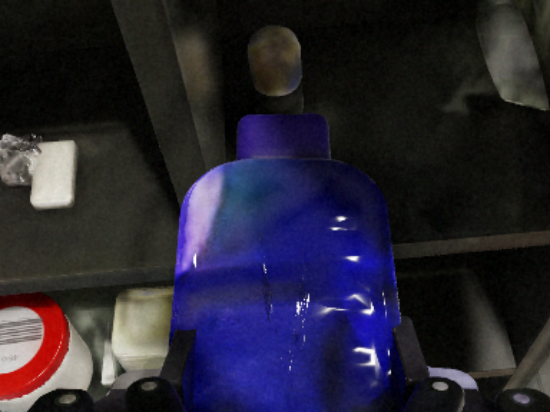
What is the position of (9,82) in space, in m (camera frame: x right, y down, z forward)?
(-0.198, -0.092, 0.519)

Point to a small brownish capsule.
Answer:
(274,59)

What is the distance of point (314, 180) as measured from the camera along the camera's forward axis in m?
0.230

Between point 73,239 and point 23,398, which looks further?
point 23,398

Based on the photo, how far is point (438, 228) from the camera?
424 millimetres

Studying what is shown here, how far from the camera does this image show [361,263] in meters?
0.214

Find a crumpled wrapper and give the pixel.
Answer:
(23, 153)

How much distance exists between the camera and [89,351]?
0.655 meters

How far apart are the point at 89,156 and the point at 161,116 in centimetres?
18.2

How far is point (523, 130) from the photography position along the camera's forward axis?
0.462 meters

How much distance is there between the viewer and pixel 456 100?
0.480 metres

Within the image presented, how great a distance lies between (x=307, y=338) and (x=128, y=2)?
0.142 metres

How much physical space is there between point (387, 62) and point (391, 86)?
24mm

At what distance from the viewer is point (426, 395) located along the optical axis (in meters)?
0.166

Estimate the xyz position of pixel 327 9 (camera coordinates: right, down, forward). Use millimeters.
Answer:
(39, -148, 516)

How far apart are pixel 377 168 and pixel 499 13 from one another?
0.150 metres

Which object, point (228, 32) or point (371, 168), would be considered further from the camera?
point (228, 32)

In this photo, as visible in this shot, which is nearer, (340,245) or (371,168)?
(340,245)

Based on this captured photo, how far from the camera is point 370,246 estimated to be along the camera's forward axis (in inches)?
8.56

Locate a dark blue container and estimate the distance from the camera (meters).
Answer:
(280, 242), 0.217 meters
